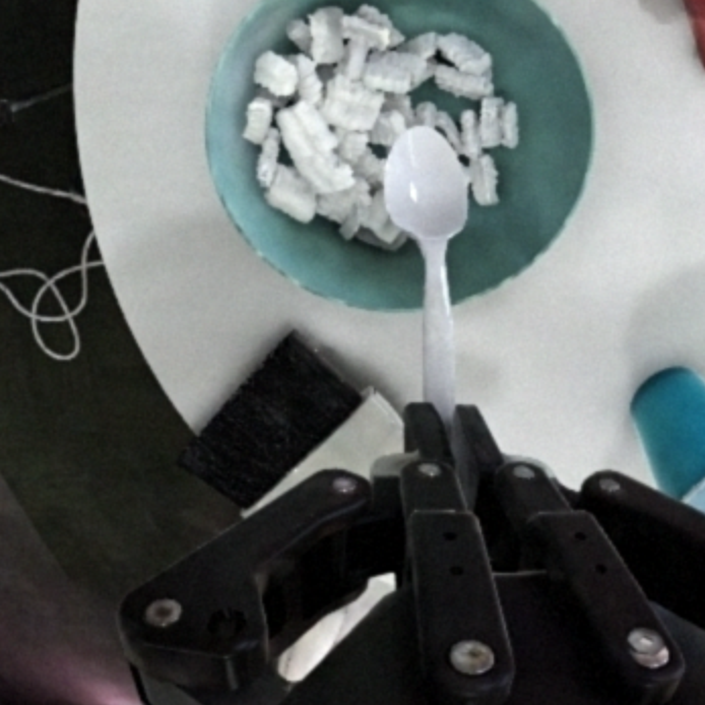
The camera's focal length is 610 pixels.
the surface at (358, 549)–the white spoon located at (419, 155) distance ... 15.3 cm.
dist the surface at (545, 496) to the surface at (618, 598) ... 3.6 cm.
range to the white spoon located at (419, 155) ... 21.8 cm.
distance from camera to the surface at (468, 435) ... 14.8 cm.
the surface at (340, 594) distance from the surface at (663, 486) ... 29.7 cm.
